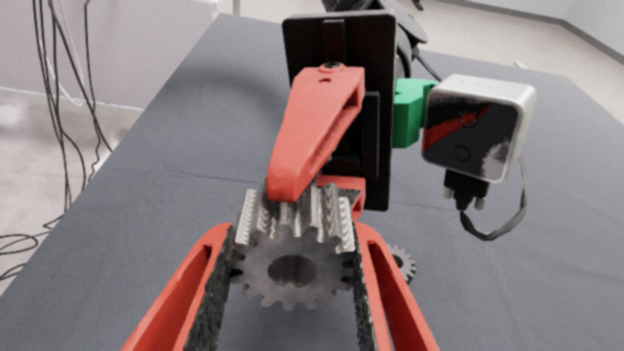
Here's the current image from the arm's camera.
| closer one (the spot at (x=269, y=41), the metal gear @ (x=258, y=254)) | metal gear @ (x=258, y=254) |
| distance from camera to the spot at (x=476, y=161) (centimeters) | 16 |
| farther item, the spot at (x=416, y=189) vs the spot at (x=552, y=79) | spot at (x=552, y=79) |
| the spot at (x=335, y=218) camera range (centimeters) | 10 |
| the spot at (x=544, y=179) distance from lens (centimeters) | 51 |
| measured depth of the spot at (x=105, y=72) (centimeters) | 124 |
